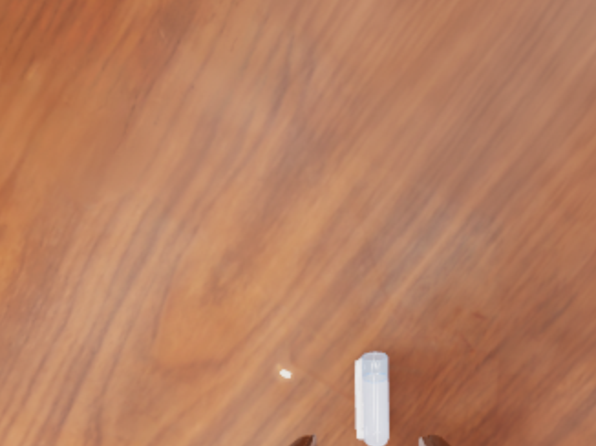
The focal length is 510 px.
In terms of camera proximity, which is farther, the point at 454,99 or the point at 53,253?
the point at 53,253

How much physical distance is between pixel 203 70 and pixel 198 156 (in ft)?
0.112

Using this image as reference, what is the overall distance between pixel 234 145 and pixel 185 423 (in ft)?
0.427

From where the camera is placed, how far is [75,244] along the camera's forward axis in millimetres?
242

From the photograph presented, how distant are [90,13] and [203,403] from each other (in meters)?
0.170

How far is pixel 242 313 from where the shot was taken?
23.3cm

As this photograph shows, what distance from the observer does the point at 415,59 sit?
0.213m

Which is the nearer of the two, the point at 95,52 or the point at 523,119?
the point at 523,119

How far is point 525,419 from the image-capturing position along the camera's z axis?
217 mm

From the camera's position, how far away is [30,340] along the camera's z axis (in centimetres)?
24.9

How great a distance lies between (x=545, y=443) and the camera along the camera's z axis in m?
0.216

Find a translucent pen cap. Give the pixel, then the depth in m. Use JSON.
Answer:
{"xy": [375, 371], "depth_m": 0.214}

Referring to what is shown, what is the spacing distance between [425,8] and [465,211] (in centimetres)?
8.2

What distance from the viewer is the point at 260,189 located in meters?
0.227

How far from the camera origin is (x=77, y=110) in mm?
236

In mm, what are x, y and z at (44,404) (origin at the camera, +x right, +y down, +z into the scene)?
(-116, 86, 251)

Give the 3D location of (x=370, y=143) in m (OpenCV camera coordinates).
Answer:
(0.032, -0.033, 0.218)
